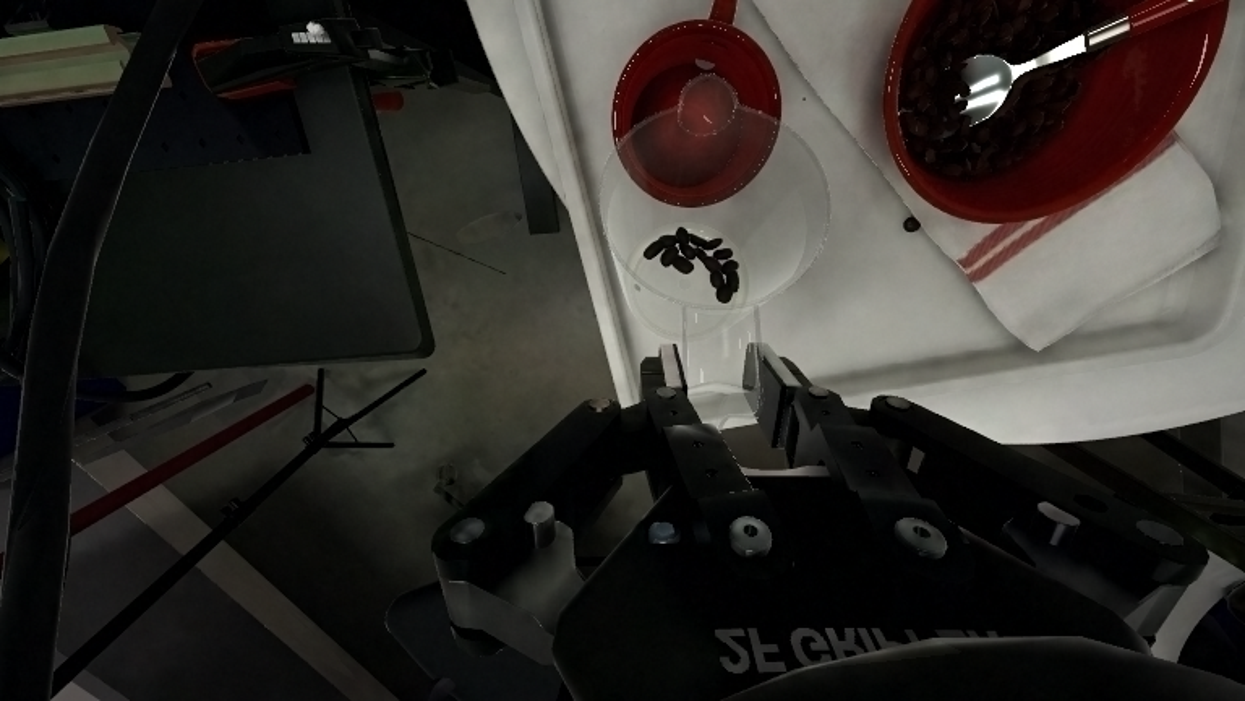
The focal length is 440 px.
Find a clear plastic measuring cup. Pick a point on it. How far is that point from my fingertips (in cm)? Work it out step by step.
Where the fingertips would meet: at (711, 369), depth ≈ 16.8 cm
Clear plastic measuring cup: at (671, 164), depth ≈ 19.3 cm
Forward = object depth − fingertip depth = 19.3 − 16.8 = 2.5 cm
Right of the fingertips ≈ -1.2 cm
Down from the fingertips ≈ -8.8 cm
Straight-line distance = √(forward² + right² + down²) = √(2.5² + (-1.2)² + (-8.8)²) = 9.2 cm
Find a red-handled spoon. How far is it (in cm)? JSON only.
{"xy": [983, 83], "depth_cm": 27.4}
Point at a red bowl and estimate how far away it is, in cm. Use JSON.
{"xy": [1120, 125], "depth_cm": 25.8}
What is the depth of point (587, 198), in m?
0.323
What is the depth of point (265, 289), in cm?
31.1
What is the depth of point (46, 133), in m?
0.275
